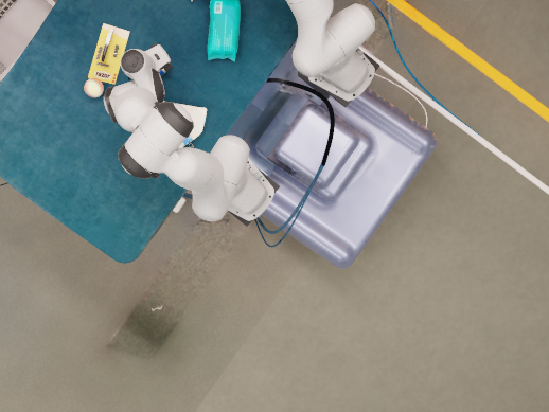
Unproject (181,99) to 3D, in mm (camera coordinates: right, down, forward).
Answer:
(-305, -352, 2754)

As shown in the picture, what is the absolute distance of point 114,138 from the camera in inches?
108.79

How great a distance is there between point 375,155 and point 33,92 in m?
1.23

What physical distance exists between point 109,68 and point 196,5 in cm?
35.1

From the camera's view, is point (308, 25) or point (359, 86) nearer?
point (308, 25)

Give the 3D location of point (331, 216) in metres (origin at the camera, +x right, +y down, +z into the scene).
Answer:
(0.208, 0.039, 3.106)

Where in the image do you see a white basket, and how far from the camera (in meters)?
(35,11), 3.487 meters

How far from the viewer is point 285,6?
2738 millimetres

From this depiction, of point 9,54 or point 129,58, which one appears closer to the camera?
point 129,58

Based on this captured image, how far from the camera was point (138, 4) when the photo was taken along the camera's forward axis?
2.75 meters

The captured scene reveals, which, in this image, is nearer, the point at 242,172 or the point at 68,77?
the point at 242,172

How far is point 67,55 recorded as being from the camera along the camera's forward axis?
276.0 cm

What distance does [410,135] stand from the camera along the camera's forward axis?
3071 mm

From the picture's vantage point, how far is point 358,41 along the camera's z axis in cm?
236.3

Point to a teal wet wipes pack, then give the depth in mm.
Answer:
(226,33), 2704 mm

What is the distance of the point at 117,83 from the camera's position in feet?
9.05

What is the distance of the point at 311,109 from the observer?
2716 millimetres

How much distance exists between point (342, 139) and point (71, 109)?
901mm

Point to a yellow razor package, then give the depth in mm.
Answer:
(106, 66), 2744 mm

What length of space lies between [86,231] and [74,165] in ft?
0.73
